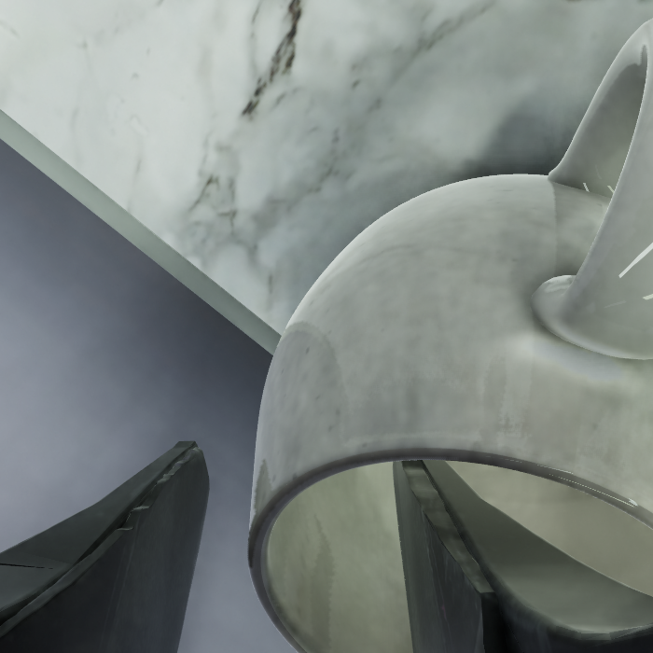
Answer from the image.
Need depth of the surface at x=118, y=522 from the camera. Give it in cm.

Approximately 10.0 centimeters

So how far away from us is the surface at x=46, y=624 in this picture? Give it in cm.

Approximately 7.4 centimeters

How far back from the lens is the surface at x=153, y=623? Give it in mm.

Approximately 113 millimeters

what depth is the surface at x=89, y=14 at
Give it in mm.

Approximately 165 millimeters

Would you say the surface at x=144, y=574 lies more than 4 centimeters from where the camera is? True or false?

True

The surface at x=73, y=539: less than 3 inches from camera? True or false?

False

